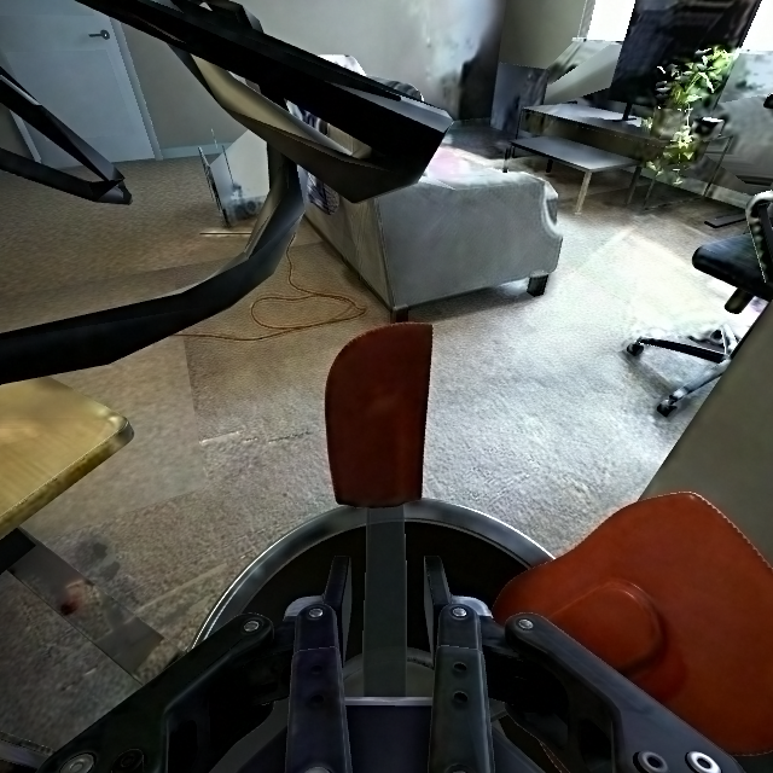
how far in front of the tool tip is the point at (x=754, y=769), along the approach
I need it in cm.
4.8 centimetres
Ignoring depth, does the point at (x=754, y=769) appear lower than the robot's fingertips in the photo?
yes
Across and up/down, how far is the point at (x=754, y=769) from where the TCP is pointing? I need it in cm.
20.1 centimetres right, 13.5 centimetres down
